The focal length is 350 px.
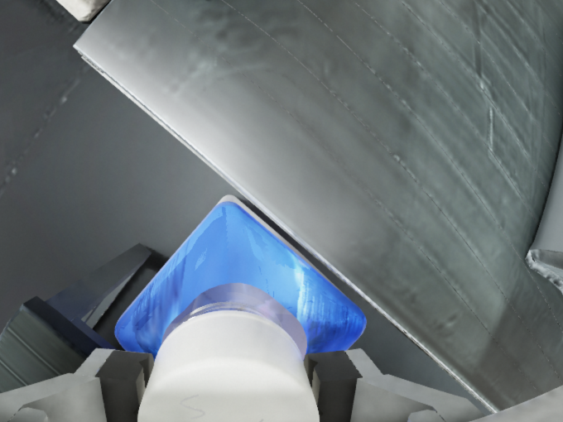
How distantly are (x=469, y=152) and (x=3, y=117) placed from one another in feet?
1.06

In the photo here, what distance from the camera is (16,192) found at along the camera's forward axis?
230 millimetres

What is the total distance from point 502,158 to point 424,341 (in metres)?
0.07

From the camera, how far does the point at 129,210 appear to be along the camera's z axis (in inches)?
9.67

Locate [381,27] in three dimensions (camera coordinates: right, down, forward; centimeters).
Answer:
(3.5, -6.1, 10.6)

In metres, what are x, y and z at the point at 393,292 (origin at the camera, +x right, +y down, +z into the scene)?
(0.038, 0.027, 0.114)

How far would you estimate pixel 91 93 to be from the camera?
234 mm

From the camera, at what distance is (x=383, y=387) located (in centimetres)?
6.4

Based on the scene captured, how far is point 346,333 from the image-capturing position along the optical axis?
4.74 inches

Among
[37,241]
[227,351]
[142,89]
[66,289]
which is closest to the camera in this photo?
[227,351]

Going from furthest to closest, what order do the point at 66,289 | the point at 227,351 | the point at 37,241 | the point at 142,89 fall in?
the point at 37,241 > the point at 66,289 > the point at 142,89 > the point at 227,351

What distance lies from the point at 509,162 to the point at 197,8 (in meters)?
0.12

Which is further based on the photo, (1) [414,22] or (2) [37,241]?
(2) [37,241]

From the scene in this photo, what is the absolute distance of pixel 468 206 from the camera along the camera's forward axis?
0.12m

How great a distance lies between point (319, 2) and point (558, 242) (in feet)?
0.39

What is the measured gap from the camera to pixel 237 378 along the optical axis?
62 mm

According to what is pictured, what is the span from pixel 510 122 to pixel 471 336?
8.3 cm

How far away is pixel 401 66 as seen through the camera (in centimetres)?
10.8

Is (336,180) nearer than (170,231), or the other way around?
(336,180)

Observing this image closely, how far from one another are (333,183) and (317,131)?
0.02m

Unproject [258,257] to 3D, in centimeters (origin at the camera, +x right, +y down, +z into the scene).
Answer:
(-0.7, 1.5, 11.3)

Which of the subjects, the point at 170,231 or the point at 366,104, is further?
the point at 170,231

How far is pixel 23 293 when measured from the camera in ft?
0.78
